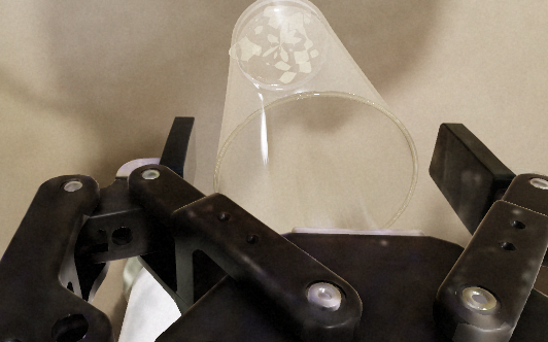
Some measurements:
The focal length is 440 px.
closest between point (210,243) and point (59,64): Point (210,243)
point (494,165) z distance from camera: 5.2 inches
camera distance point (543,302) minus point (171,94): -8.7 inches
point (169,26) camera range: 11.0 inches
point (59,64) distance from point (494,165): 10.6 inches
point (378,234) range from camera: 4.0 inches
